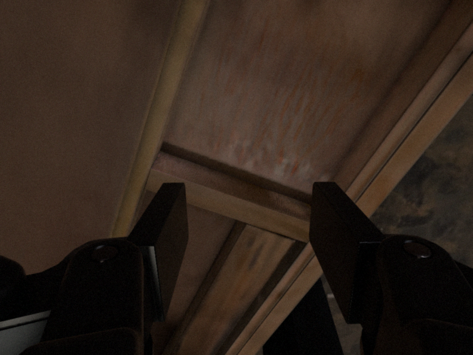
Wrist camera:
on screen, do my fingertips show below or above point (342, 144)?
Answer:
below
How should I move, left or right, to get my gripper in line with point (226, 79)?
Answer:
left
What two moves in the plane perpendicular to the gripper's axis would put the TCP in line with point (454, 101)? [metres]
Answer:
0.155 metres to the right, 0.022 metres up
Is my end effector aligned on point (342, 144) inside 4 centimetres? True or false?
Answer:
false
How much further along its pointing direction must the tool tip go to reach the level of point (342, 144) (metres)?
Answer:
0.180 metres
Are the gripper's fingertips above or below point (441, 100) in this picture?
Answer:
below
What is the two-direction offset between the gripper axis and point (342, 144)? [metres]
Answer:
0.094 metres to the right, 0.023 metres down
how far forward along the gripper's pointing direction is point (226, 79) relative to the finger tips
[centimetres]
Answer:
17.1 centimetres
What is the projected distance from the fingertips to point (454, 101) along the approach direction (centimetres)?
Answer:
13.2 centimetres
